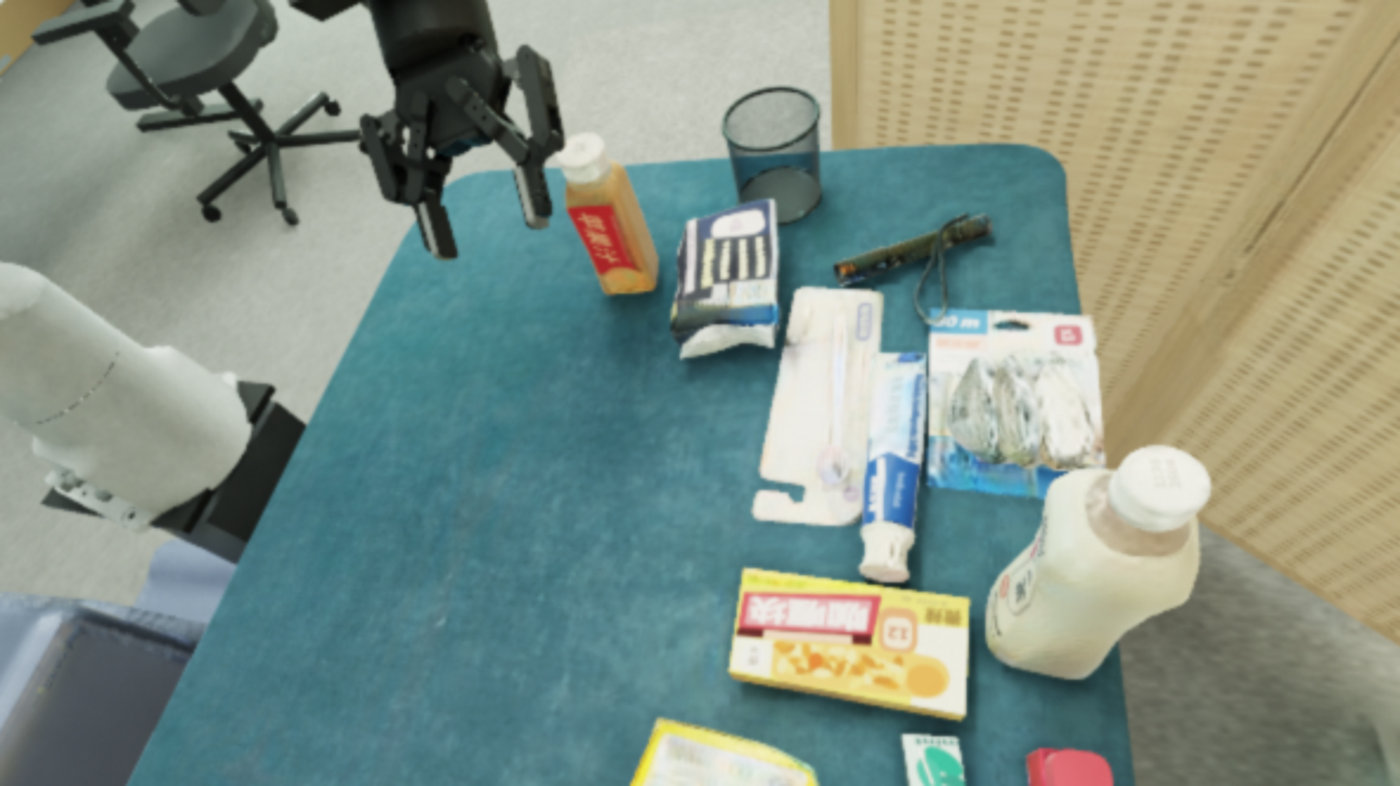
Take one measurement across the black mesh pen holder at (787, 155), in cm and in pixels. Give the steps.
True size ≈ 12.6 cm
Opposite edges: (763, 87), (793, 222)
Apparent size = √((793 − 763)² + (222 − 87)²) = 138 px
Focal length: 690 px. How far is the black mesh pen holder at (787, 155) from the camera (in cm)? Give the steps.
Distance = focal length × true size ÷ apparent size = 690 × 12.6 ÷ 138 = 63.0 cm
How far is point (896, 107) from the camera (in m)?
0.854
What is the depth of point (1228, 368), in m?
0.916
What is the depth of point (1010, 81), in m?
0.755
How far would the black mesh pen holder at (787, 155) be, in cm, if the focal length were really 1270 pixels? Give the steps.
Distance = focal length × true size ÷ apparent size = 1270 × 12.6 ÷ 138 = 116.0 cm
